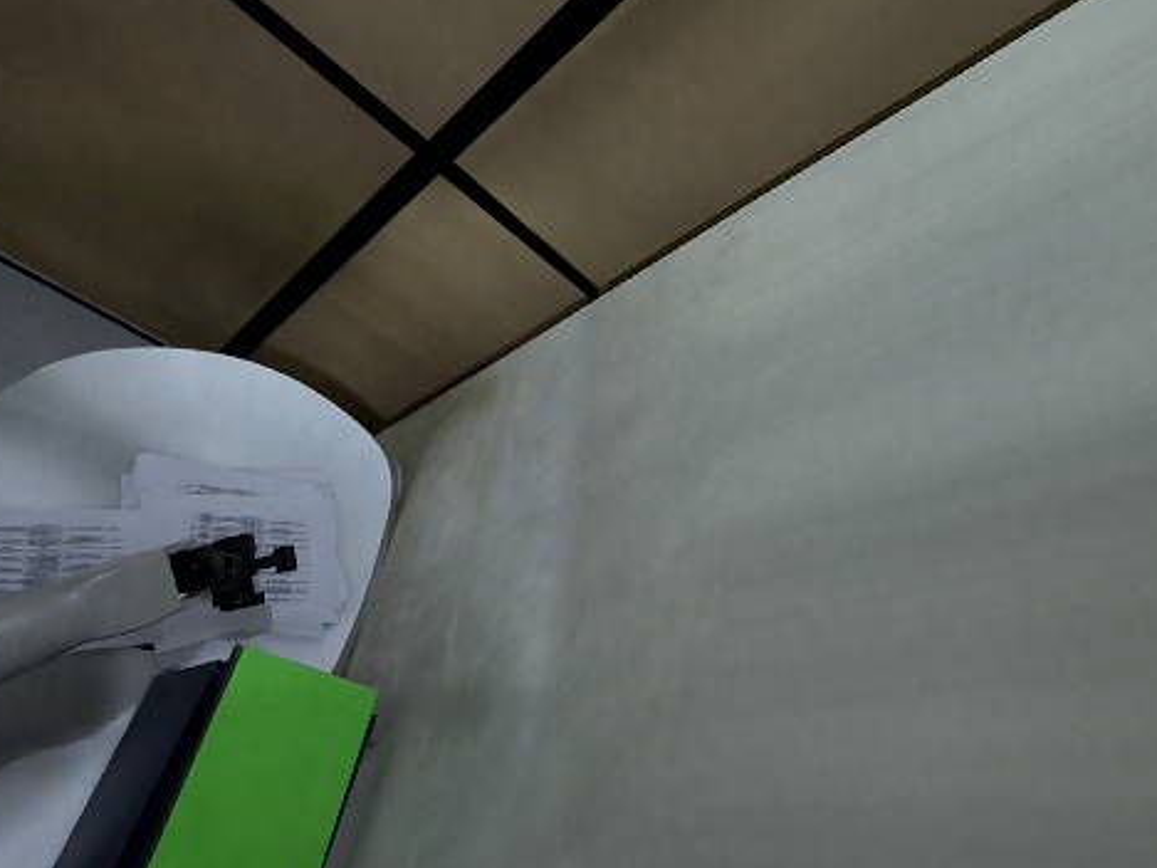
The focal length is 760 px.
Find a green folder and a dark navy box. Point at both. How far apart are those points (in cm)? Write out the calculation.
Green folder: pixel (226, 799), depth ≈ 98.6 cm
Dark navy box: pixel (132, 792), depth ≈ 99.3 cm
Difference in the image plane ≈ 12.6 cm
Depth difference = 99.3 - 98.6 = 0.7 cm
Distance = sqrt(difference in the image plane^2 + depth difference^2) = sqrt(12.6^2 + 0.7^2) = 12.6 cm
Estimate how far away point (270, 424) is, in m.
1.471
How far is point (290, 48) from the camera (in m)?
1.288
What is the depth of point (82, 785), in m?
1.103
